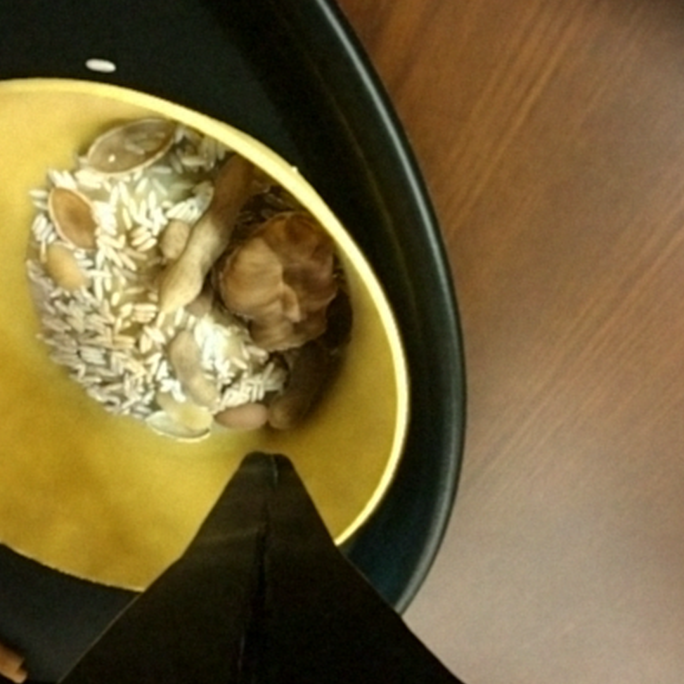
(1) Need the left-right offset of the nut shell at <80, 225> wrt the fingertips. (Unit: centimeters) Number only. Count right as positive.
Solution: -4.6
(2) By how much should the gripper move forward to bring its tips level with the nut shell at <80, 225> (centimeters)? Number only.
Solution: 6.8
(3) How far must the jaws travel forward to reach the level of the point at <395, 437> (centimeters)? Number only.
Solution: 1.6
(4) As viewed from the wrist camera, by how much is the nut shell at <80, 225> above or below the gripper's line (centimeters)? Number only. Use signs: + is down.
Solution: -2.3
(5) is the gripper right of the point at <395, 437>
Solution: Nope
